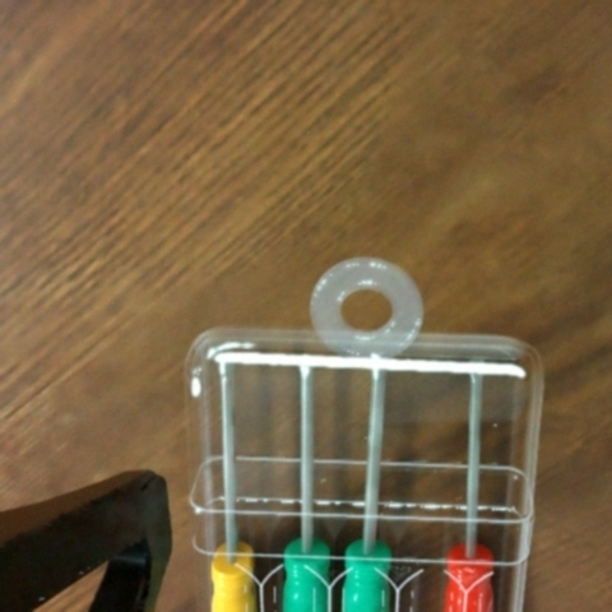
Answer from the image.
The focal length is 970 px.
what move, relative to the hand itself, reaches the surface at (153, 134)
That's 0.051 m to the left, 0.060 m up and 0.030 m forward.
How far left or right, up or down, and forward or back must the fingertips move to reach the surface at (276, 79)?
Move 0.027 m to the left, 0.070 m up and 0.028 m forward.
